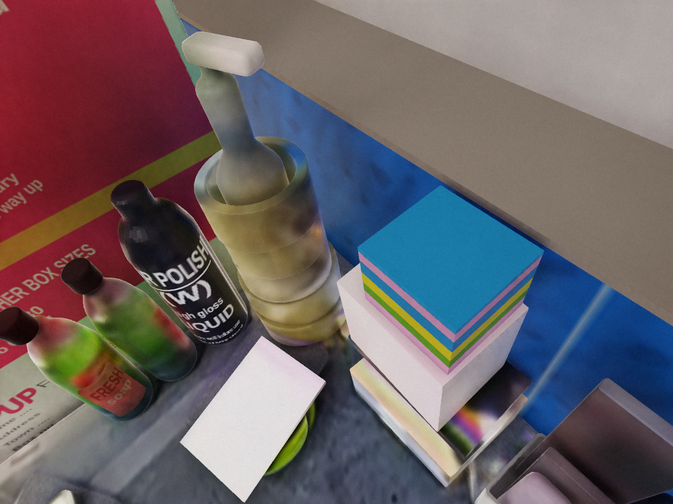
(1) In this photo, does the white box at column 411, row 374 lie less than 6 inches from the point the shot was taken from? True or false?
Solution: False
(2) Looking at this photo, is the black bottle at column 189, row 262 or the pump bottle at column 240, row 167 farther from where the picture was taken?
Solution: The black bottle is further.
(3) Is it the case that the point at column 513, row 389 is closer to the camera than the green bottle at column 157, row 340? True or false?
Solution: True
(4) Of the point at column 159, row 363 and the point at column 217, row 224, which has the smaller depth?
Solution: Pretty sure it's the point at column 217, row 224.
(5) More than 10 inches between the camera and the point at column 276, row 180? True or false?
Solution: True
